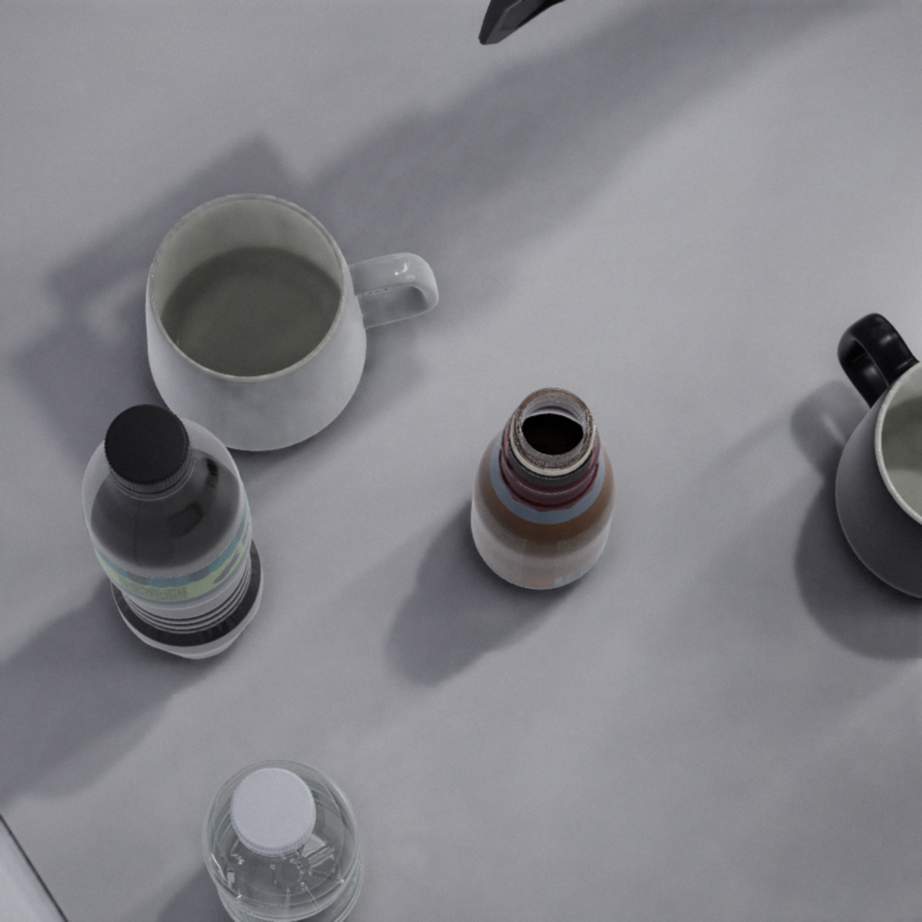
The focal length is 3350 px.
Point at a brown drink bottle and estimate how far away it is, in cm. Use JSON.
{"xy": [522, 470], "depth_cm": 129.7}
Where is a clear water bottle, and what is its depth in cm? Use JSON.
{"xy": [282, 824], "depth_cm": 122.7}
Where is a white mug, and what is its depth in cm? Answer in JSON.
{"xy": [237, 304], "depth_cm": 145.7}
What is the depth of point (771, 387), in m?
1.455
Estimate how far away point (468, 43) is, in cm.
149.5
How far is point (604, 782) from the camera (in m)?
1.410
